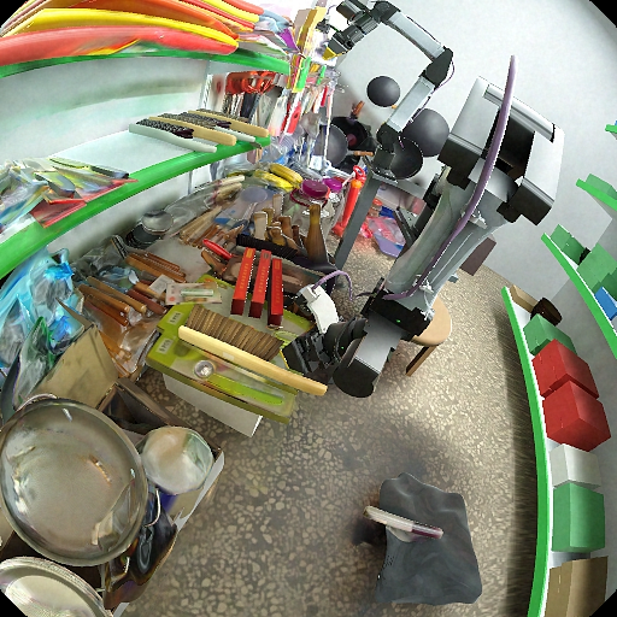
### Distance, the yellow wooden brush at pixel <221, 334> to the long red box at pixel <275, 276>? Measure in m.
That's roughly 0.217 m.

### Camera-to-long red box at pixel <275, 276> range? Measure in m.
About 0.711 m from the camera.

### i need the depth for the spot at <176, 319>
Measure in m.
It's roughly 0.595 m from the lens.

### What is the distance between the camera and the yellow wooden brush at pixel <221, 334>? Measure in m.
I'd estimate 0.569 m.

